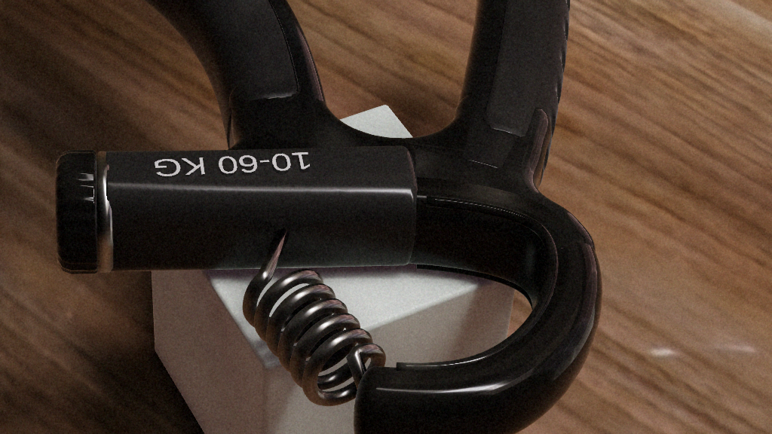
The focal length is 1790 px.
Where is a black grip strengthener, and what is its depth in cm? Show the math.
Position in the image: (268, 75)
Edge pixels: (55, 217), (575, 217)
Size in pixels = 575 - 55 = 520 px
True size ≈ 9.3 cm
Depth = focal length × true size / size in pixels = 1790 × 9.3 / 520 = 32.0 cm
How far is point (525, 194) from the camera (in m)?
0.327
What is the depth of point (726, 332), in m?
0.399
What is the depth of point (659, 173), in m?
0.433
